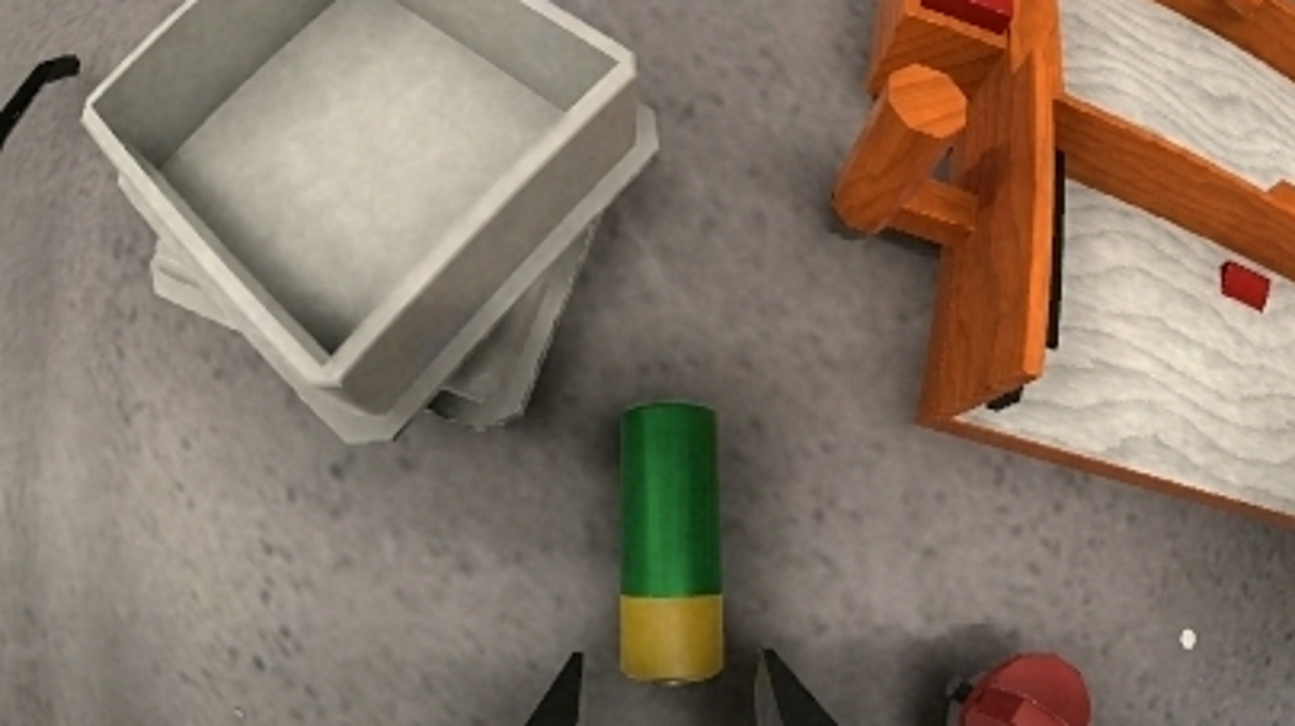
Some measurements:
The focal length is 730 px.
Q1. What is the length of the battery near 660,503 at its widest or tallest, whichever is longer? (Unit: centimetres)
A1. 4.5 cm.

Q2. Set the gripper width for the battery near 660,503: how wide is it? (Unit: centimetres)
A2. 1.6 cm.

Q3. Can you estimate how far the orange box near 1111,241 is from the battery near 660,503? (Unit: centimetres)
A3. 11.1 cm.

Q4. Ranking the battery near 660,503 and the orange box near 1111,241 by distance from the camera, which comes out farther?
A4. The orange box.

